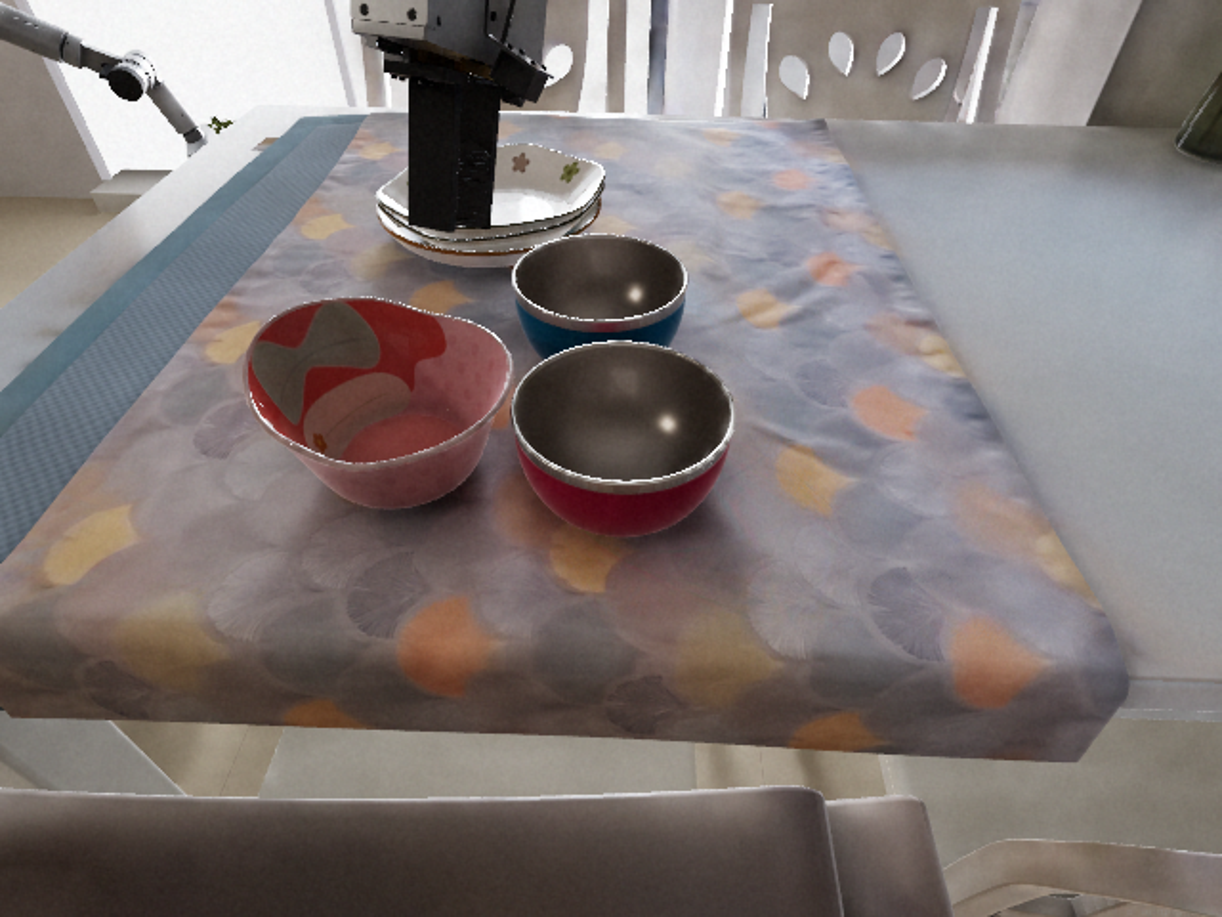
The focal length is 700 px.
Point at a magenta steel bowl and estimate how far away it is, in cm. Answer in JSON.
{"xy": [667, 440], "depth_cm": 43.6}
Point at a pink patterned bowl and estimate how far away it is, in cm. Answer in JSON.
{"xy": [358, 402], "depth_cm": 45.3}
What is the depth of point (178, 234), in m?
0.671
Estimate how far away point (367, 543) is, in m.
0.391
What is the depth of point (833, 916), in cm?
12.4
